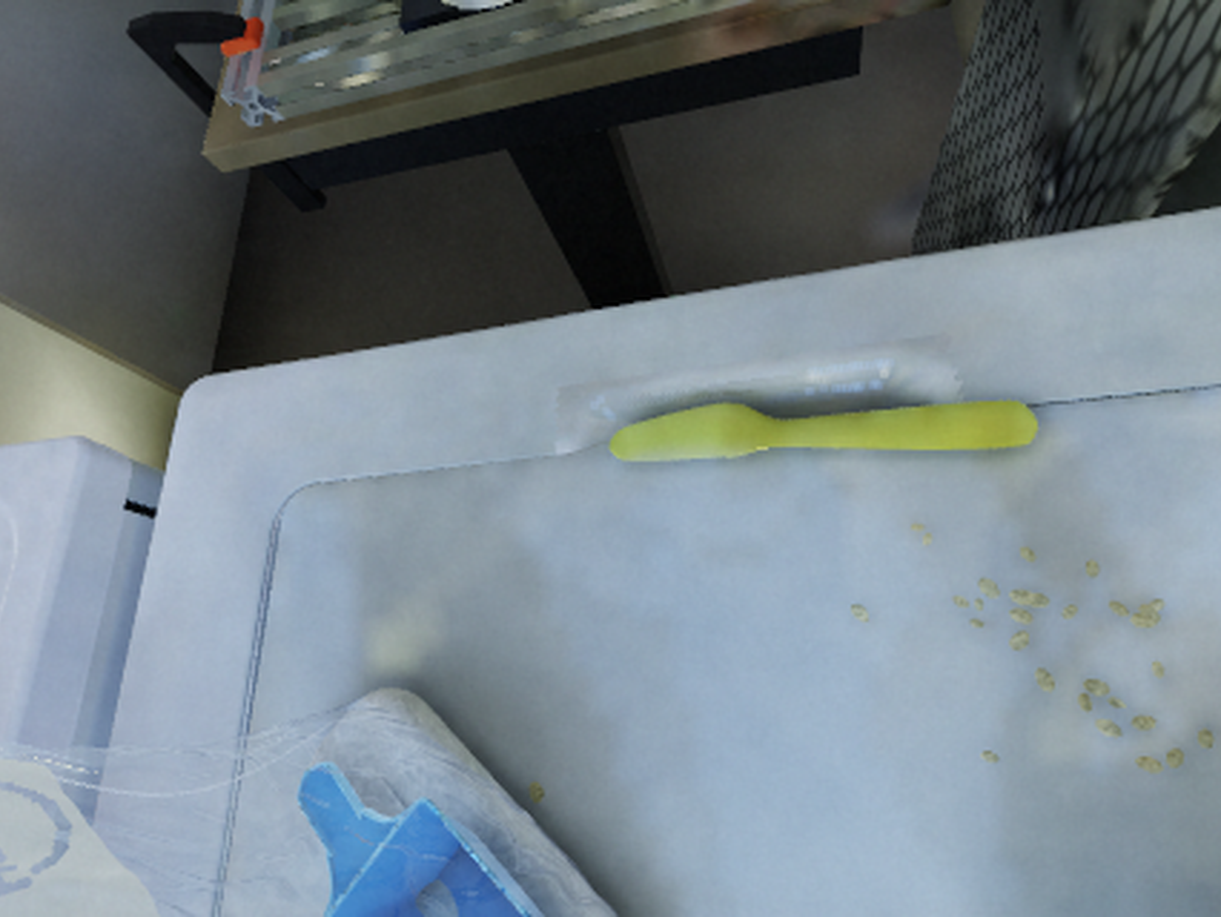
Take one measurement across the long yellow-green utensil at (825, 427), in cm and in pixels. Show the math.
Actual size ≈ 17.0 cm
Edge pixels: (616, 435), (1037, 420)
Size in pixels = √((1037 - 616)² + (435 - 420)²) = 421 px
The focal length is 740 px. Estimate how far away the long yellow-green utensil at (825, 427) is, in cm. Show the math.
Distance from the camera = focal length × actual size / size in pixels = 740 × 17.0 / 421 = 29.9 cm
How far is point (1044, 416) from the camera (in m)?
0.29
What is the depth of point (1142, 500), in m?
0.27
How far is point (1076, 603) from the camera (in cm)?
26.4
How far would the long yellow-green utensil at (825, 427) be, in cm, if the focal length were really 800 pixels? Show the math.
Distance from the camera = focal length × actual size / size in pixels = 800 × 17.0 / 421 = 32.3 cm
